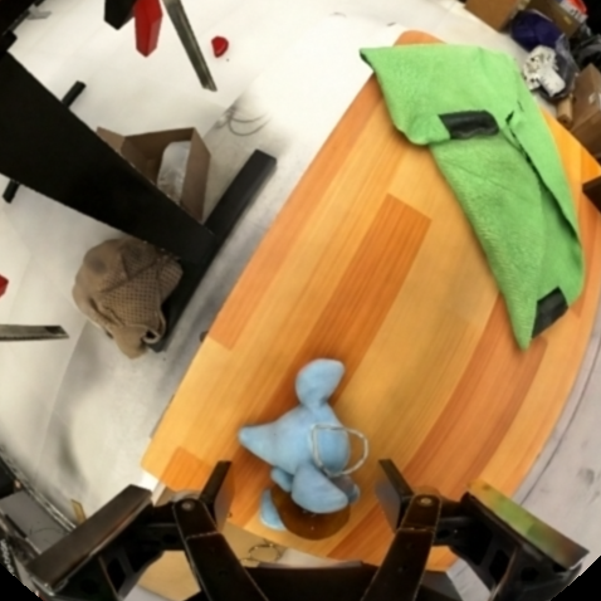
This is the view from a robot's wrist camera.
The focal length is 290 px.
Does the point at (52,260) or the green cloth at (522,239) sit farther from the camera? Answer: I'd go with the point at (52,260).
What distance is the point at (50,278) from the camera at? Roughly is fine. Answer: 29 in, roughly.
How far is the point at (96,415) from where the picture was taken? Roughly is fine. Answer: 28 in.
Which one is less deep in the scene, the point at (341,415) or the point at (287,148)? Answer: That would be the point at (341,415).
